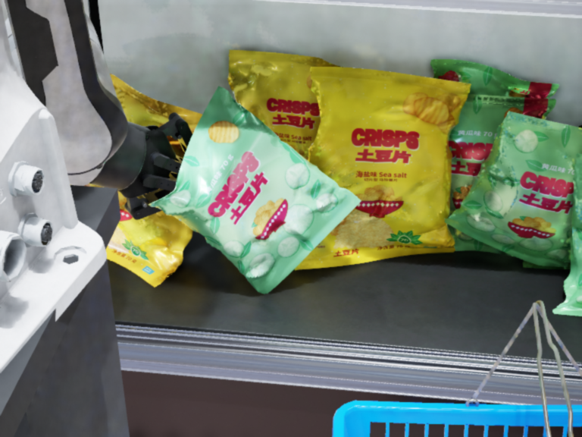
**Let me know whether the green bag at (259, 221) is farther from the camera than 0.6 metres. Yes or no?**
Yes.

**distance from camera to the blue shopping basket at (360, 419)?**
1.17 metres.

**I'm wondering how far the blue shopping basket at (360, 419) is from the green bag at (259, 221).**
0.23 metres.

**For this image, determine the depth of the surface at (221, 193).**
1.20 metres.

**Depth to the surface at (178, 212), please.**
1.21 metres.

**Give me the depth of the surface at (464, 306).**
1.28 metres.

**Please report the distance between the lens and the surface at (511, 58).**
1.35 metres.

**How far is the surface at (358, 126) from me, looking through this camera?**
1.29 metres.

